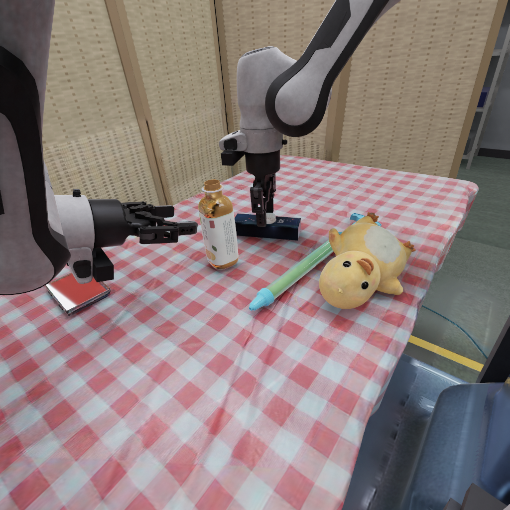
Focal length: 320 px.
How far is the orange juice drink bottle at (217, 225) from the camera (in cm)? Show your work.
True size ≈ 18.1 cm
Endpoints: (211, 179), (224, 269)
Size in pixels = √((224 - 211)² + (269 - 179)²) = 91 px
Distance = focal length × true size / size in pixels = 320 × 18.1 / 91 = 63.6 cm
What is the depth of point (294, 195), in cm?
97.1
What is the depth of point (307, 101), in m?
0.494
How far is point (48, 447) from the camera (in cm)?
38.9
